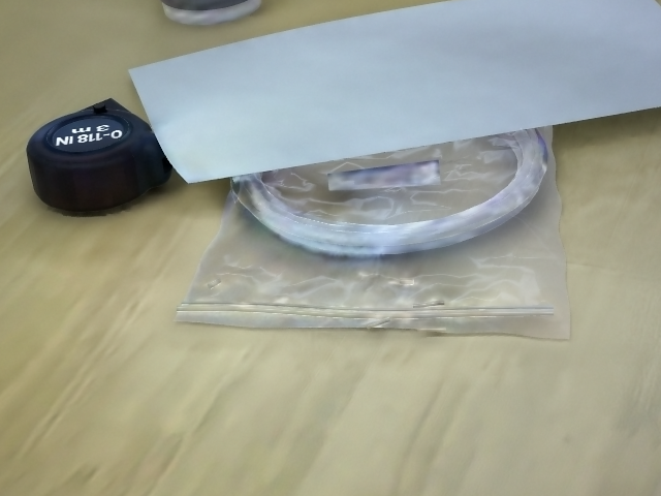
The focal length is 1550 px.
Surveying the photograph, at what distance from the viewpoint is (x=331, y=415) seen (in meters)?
0.576

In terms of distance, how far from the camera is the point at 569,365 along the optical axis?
591 millimetres

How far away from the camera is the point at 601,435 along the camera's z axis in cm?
55.4

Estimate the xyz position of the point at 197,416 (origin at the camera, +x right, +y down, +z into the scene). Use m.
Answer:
(-0.050, 0.064, 0.582)

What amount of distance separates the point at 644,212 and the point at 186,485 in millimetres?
252

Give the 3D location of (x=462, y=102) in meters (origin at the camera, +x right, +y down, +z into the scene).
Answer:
(0.063, -0.069, 0.738)

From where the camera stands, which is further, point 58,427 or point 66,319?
point 66,319

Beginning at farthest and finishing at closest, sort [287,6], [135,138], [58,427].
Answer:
1. [287,6]
2. [135,138]
3. [58,427]

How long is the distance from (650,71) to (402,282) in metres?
0.210

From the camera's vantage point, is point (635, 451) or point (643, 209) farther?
point (643, 209)

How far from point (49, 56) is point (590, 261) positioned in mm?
373

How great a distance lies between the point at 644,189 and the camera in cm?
69.8

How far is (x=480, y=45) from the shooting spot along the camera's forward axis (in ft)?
2.619

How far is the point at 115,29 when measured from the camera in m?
0.906

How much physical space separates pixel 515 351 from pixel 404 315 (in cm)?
4.8

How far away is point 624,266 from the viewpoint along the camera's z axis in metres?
0.646

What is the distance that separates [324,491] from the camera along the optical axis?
54.0 centimetres
